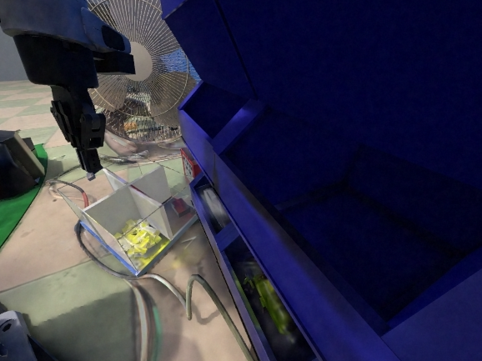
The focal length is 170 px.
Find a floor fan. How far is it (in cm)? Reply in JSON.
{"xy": [130, 7], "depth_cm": 43.5}
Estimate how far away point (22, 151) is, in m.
0.446
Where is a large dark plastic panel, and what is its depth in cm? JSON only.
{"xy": [0, 172], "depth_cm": 40.5}
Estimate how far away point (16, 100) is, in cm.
132.7
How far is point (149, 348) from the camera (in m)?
0.212
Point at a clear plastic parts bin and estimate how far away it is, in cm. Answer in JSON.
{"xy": [160, 226], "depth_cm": 28.0}
